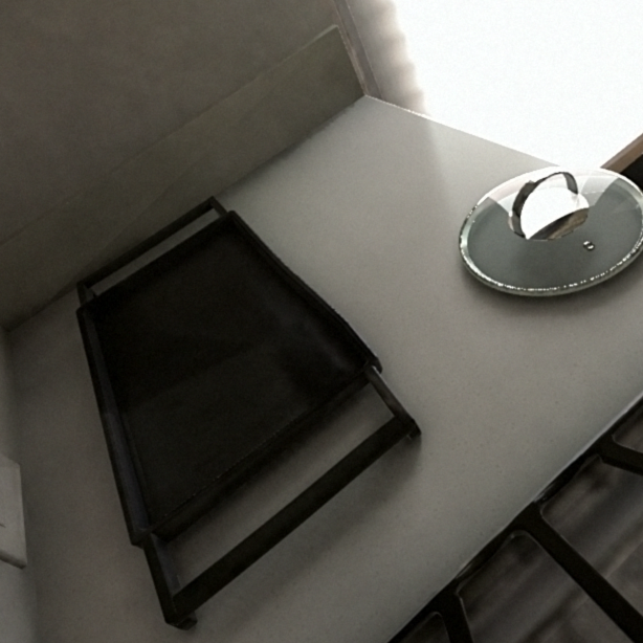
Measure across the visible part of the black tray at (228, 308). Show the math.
True size ≈ 23.5 cm
Edge pixels: (113, 472), (321, 297)
Apparent size = √((321 − 113)² + (472 − 297)²) = 272 px
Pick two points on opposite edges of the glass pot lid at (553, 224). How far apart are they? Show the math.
True size ≈ 11.2 cm
Edge pixels: (539, 170), (572, 291)
Apparent size = √((572 − 539)² + (291 − 170)²) = 125 px
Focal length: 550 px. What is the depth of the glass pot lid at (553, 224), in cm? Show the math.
Distance = focal length × true size ÷ apparent size = 550 × 11.2 ÷ 125 = 49.3 cm
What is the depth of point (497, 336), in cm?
46.3
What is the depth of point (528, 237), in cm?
49.5
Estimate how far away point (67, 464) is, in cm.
53.5
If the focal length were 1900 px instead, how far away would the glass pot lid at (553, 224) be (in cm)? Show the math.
Distance = focal length × true size ÷ apparent size = 1900 × 11.2 ÷ 125 = 170.2 cm
